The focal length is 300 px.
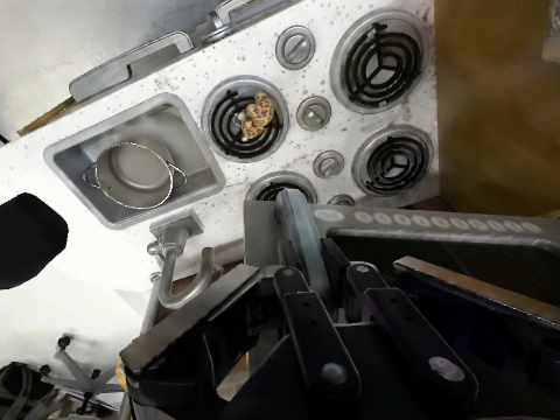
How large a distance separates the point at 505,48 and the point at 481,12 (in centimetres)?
4.9

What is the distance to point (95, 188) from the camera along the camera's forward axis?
1.708ft

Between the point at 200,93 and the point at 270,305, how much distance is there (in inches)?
15.15

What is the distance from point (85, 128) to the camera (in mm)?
428

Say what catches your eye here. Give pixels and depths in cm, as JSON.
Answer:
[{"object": "metal pot", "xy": [128, 177], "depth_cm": 55.5}, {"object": "desk chair", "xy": [71, 418], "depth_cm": 138.1}, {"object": "small spotted toy", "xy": [263, 109], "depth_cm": 39.3}, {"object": "tap spout", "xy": [167, 278], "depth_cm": 44.9}, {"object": "hob knob", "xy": [301, 44], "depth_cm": 38.7}]

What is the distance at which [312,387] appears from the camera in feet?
0.221

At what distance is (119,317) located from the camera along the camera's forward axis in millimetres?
1593

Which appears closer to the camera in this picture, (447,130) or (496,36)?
(496,36)

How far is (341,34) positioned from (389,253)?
0.317 metres

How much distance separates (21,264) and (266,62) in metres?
0.415

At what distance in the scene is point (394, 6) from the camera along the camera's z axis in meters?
0.397

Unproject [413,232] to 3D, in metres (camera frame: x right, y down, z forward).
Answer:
(0.103, 0.018, 0.246)

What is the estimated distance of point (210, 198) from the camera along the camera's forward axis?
533 millimetres

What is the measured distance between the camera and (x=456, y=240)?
0.843 ft

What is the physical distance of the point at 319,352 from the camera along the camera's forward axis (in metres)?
0.076

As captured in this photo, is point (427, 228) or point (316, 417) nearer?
point (316, 417)

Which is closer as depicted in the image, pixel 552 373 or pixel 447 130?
pixel 552 373

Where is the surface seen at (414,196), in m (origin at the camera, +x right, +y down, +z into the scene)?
(0.247, -0.025, 0.587)
